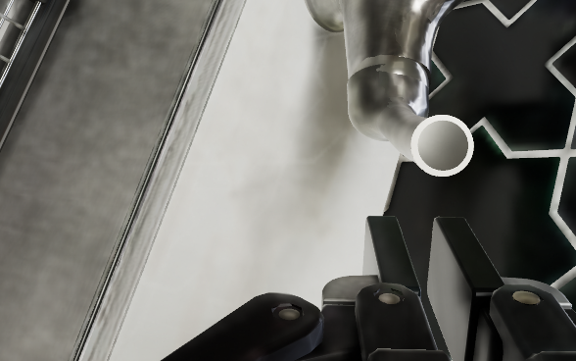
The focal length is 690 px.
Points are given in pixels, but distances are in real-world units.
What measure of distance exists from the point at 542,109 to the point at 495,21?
0.251 feet

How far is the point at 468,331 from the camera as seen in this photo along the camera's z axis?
0.135 m

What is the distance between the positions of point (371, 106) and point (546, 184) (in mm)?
108

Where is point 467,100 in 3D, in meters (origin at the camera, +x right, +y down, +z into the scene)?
(0.104, -0.046, 0.400)

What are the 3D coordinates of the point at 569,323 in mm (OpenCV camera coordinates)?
(47, 24, 116)

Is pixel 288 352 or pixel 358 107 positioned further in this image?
pixel 358 107

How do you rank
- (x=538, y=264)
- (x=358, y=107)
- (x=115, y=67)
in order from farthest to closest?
(x=115, y=67), (x=538, y=264), (x=358, y=107)

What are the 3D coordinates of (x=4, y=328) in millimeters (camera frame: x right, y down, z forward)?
(-148, 77, 360)

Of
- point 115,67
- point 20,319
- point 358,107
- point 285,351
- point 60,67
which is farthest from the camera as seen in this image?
point 60,67

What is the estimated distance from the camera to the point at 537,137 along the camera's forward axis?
14.00 inches

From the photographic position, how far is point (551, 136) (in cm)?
35.0

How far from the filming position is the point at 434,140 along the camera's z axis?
0.686 ft

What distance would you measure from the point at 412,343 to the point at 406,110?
0.174 m

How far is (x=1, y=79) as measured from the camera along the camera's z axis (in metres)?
0.481

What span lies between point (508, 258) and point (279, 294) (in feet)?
0.792

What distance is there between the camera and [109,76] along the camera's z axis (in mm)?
404

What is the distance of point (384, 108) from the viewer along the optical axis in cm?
28.7

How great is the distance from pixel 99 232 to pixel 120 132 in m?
0.058

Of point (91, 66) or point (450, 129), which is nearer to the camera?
point (450, 129)

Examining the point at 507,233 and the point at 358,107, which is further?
the point at 507,233

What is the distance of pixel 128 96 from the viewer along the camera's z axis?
0.376 m

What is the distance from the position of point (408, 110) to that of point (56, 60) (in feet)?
0.948

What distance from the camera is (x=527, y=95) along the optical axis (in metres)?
0.371
